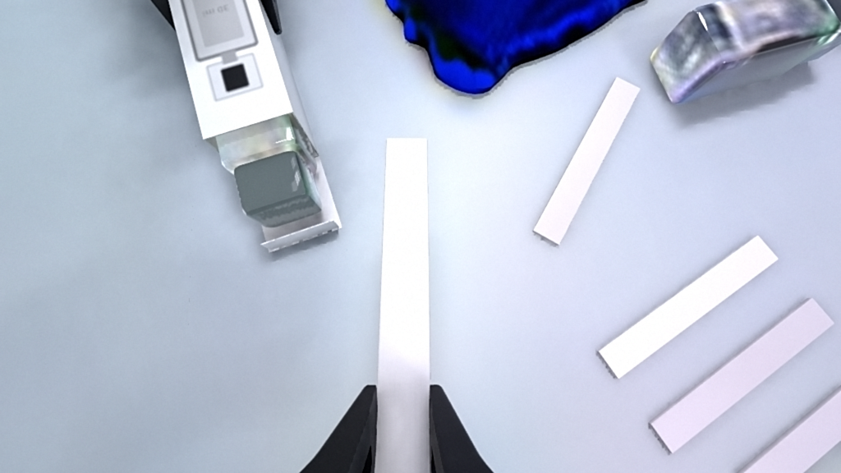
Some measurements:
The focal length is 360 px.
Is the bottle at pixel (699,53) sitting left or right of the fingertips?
right
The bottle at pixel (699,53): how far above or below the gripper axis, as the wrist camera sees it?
10.1 cm up
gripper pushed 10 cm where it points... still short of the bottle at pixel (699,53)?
yep
